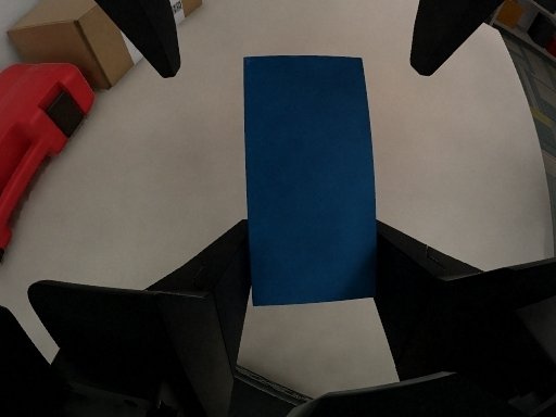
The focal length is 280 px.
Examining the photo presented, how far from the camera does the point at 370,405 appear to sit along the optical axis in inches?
0.83

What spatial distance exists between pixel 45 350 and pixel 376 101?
0.423m

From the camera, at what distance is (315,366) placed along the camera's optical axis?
18.4 centimetres

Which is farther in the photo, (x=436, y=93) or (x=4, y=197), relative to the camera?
(x=436, y=93)

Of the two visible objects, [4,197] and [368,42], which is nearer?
[4,197]

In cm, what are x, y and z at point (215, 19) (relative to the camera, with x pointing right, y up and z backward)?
(-9.6, 29.0, -36.2)

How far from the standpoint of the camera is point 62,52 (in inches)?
9.87

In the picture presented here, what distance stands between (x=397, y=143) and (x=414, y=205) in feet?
0.225

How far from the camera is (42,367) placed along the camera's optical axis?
0.033 metres

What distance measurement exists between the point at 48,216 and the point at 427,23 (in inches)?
13.22

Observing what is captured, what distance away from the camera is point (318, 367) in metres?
0.184

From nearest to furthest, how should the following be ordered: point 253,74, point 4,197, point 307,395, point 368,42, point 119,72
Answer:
point 253,74 < point 307,395 < point 4,197 < point 119,72 < point 368,42

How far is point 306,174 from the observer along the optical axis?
0.085m

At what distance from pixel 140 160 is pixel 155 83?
0.115 m

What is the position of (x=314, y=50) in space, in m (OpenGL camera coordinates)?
(0.047, 0.203, -0.325)

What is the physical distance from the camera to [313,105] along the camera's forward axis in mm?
84

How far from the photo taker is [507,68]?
1.146 feet

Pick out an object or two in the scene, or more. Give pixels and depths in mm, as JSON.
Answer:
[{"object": "blue block", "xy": [316, 258], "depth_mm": 85}]
